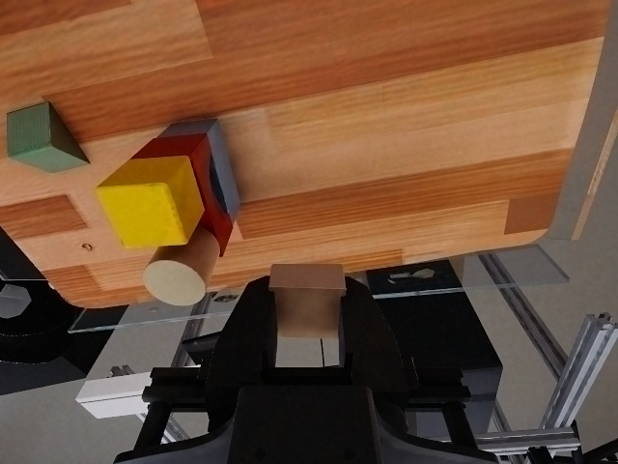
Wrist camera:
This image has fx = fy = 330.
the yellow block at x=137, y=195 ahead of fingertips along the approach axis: 1.3 centimetres
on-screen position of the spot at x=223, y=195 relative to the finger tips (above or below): Above
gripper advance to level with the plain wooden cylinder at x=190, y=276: 1.1 centimetres
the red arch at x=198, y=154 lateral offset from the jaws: Left by 5.2 centimetres
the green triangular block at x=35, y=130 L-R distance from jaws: Left by 15.7 centimetres
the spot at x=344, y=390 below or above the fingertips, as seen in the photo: Below
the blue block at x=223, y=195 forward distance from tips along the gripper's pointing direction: 7.1 centimetres
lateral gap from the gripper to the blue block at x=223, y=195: Left by 5.0 centimetres
